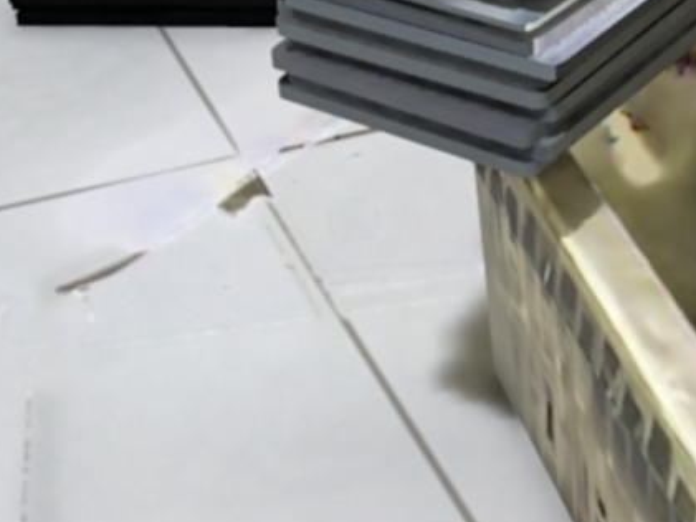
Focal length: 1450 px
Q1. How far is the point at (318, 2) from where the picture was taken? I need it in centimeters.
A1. 31.6 cm

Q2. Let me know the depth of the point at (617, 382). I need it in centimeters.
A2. 31.7 cm

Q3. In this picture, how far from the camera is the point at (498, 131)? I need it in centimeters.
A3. 30.3 cm

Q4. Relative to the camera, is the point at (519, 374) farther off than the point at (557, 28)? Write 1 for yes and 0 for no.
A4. 1

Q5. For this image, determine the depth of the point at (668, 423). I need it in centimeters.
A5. 29.2 cm

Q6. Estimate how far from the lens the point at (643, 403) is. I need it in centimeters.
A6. 30.4 cm

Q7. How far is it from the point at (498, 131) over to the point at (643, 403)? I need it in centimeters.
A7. 6.5 cm

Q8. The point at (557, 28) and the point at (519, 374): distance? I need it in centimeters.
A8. 20.7 cm

